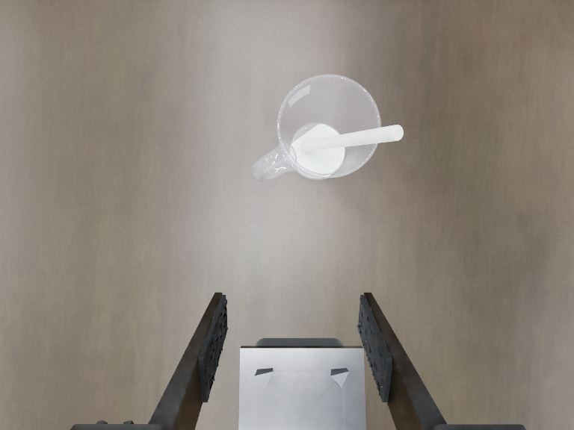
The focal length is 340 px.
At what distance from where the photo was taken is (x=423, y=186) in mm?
376

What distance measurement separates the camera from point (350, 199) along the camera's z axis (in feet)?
1.231

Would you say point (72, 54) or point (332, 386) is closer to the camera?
point (332, 386)

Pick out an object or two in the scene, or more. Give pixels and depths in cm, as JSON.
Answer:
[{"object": "white straw", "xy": [319, 145], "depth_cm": 32.7}]

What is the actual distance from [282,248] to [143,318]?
0.169m

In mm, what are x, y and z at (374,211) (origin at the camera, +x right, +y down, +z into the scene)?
(97, -4, 375)

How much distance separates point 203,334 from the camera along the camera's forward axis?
0.491ft

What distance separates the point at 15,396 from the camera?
1.210 ft

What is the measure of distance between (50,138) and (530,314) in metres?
0.561

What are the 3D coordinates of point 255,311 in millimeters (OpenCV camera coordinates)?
(-34, 106, 372)

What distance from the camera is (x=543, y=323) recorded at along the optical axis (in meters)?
0.375

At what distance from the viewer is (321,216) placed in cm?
37.5

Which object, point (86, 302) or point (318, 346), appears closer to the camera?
point (318, 346)

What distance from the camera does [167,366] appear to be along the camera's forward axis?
37.1 cm

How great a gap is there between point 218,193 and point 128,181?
10.0 cm

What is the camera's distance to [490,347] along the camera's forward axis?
14.72 inches

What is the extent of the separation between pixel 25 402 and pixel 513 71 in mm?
646

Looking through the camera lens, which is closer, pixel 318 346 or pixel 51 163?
pixel 318 346
